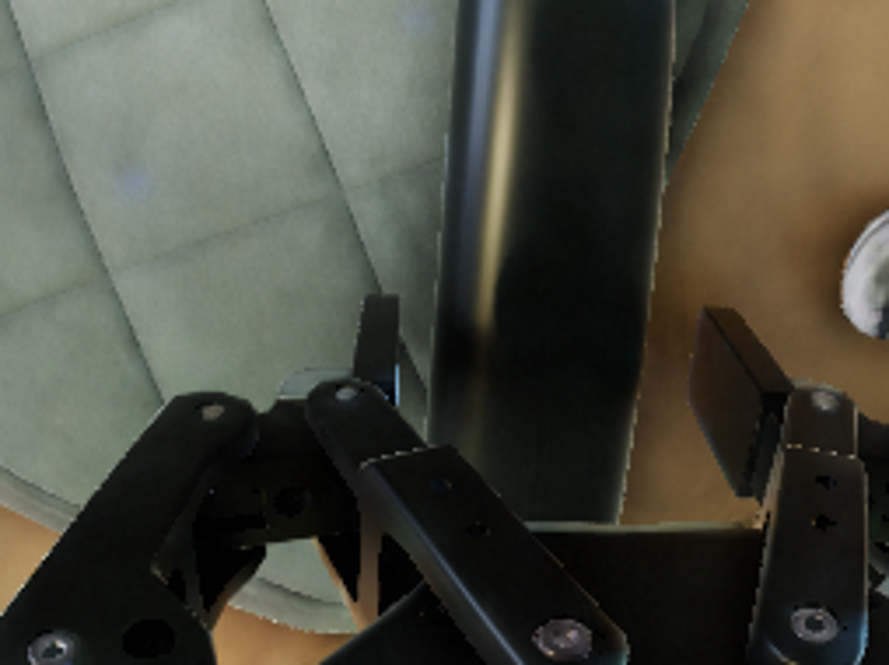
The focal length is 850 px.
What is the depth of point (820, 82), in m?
0.17
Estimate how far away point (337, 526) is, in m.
0.12
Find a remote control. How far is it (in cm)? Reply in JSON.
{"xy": [533, 376], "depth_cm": 15.6}
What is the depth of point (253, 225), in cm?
17.6
